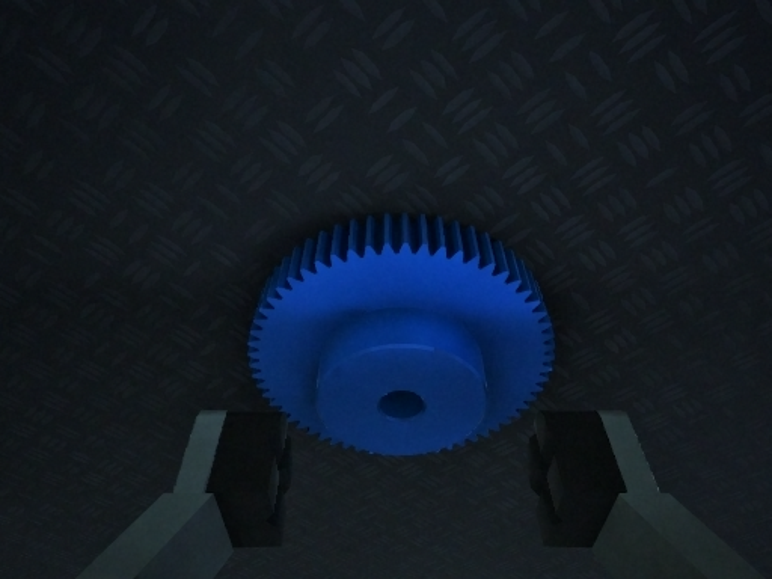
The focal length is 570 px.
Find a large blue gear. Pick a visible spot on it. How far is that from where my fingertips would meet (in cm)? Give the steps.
Where the fingertips would meet: pixel (410, 424), depth ≈ 10.6 cm
Large blue gear: pixel (427, 311), depth ≈ 10.7 cm
Ahead = object depth - fingertip depth = 10.7 - 10.6 = 0.1 cm
Right of the fingertips ≈ 0.3 cm
Down from the fingertips ≈ -2.1 cm
Straight-line distance = √(ahead² + right² + down²) = √(0.1² + 0.3² + (-2.1)²) = 2.1 cm
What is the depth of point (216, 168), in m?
0.100
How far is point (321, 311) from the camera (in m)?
0.107
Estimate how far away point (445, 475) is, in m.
0.162
